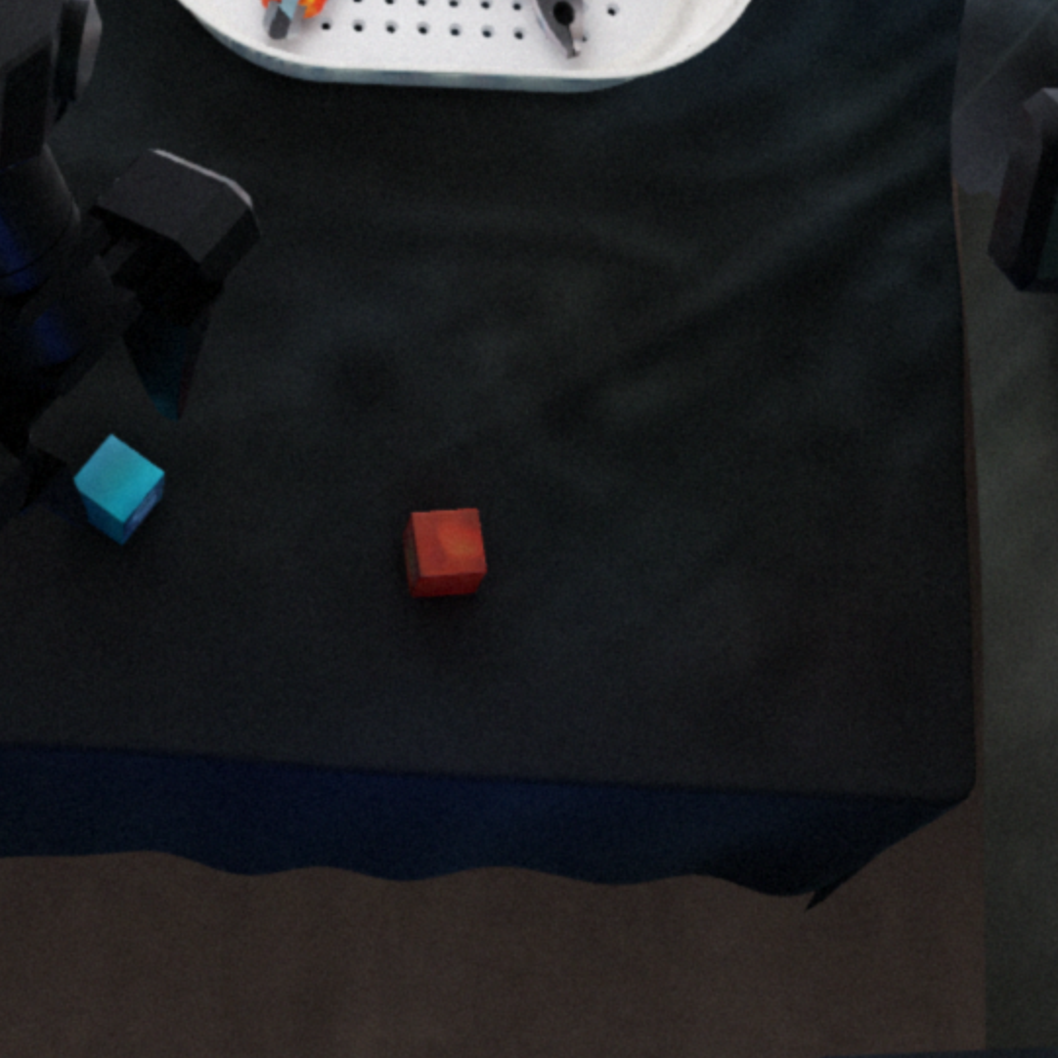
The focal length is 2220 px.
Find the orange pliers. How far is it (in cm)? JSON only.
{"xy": [548, 4], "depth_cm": 108.1}
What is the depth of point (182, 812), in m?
1.047
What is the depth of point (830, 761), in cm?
99.9
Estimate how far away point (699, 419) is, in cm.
104.2
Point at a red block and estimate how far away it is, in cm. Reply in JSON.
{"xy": [435, 558], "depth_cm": 97.3}
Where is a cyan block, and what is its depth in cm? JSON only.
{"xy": [120, 484], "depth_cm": 96.5}
